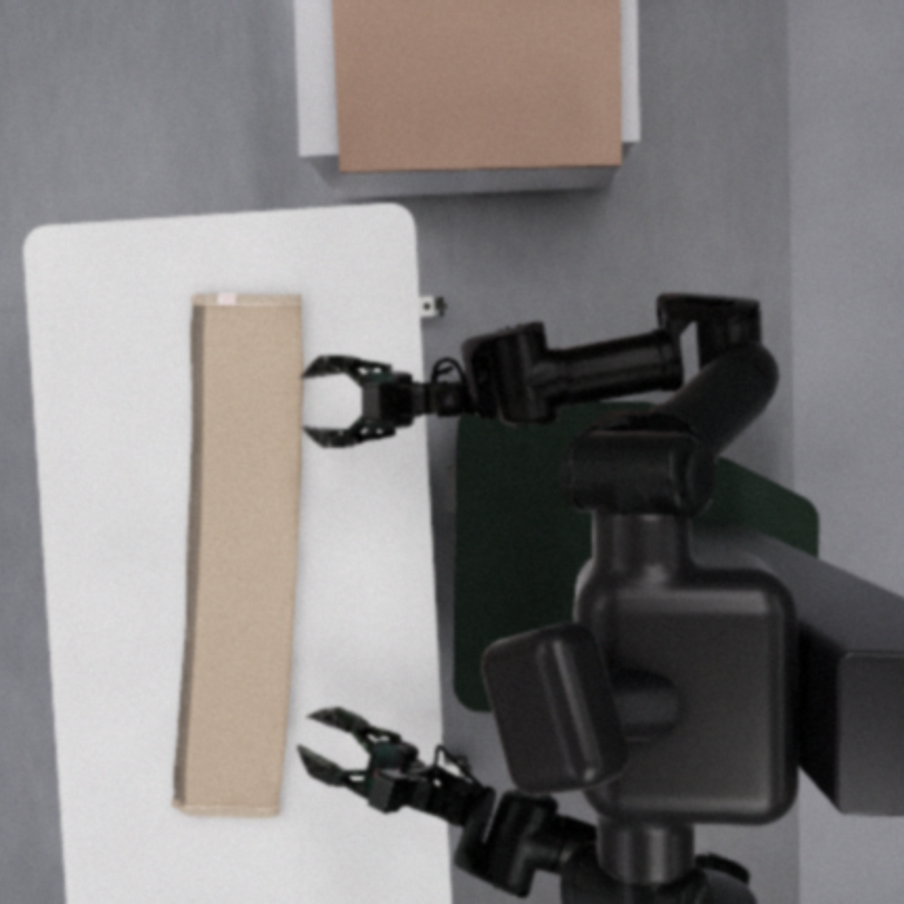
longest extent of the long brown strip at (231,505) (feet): 3
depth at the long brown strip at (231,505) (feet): 6
